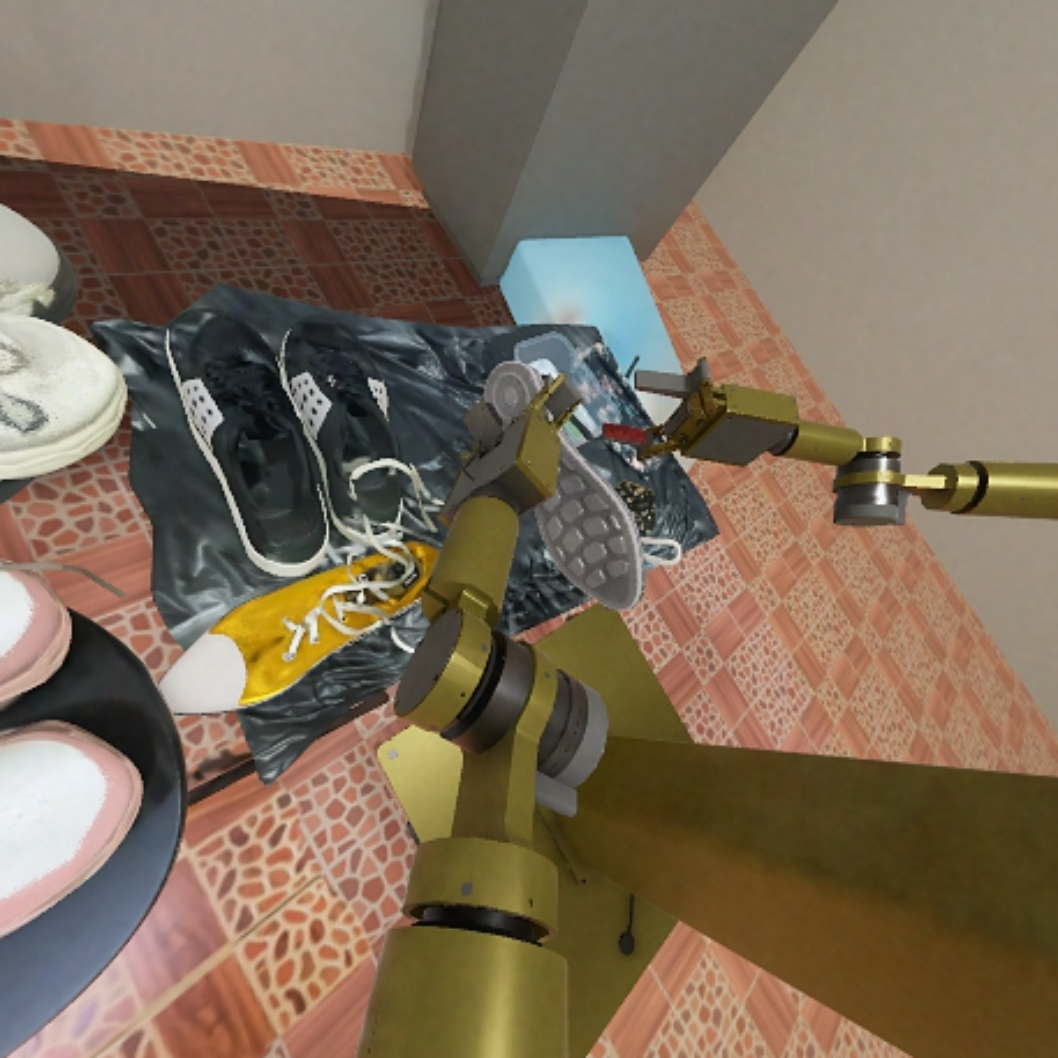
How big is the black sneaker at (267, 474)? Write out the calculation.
Real size ≈ 32.7 cm
Edges: (198, 308), (308, 571)
Size in pixels = √((308 - 198)² + (571 - 308)²) = 285 px
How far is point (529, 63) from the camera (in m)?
0.910
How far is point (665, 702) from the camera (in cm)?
77.9
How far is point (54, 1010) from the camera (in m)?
0.277
